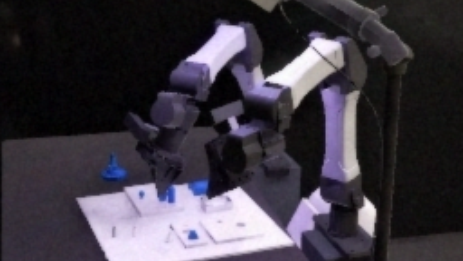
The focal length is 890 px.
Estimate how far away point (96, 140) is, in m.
2.48
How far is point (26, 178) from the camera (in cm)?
219.7
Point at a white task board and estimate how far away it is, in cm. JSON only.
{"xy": [236, 220], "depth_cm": 196.9}
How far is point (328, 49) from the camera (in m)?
1.72
